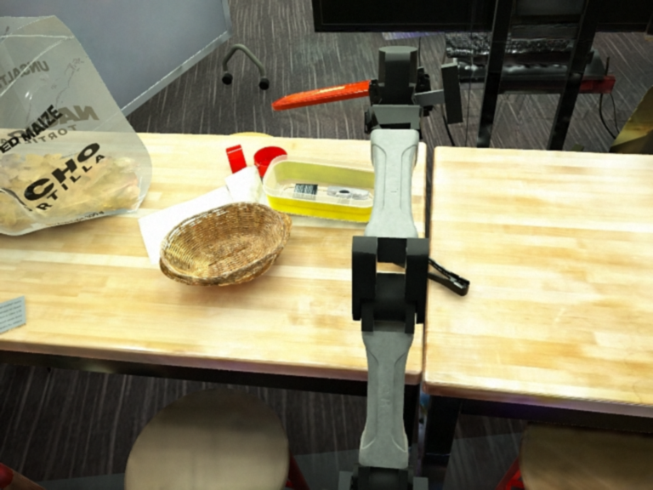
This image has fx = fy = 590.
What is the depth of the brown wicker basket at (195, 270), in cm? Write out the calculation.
Physical size ~ 22.7 cm
Opposite edges: (164, 264), (284, 221)
Size in pixels = sqrt((284 - 164)**2 + (264 - 221)**2) = 127 px
Distance from the camera = focal length * physical size / size in pixels = 590 * 22.7 / 127 = 105.5 cm
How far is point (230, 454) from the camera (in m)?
1.19
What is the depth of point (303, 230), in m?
1.16
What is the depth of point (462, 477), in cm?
175.4
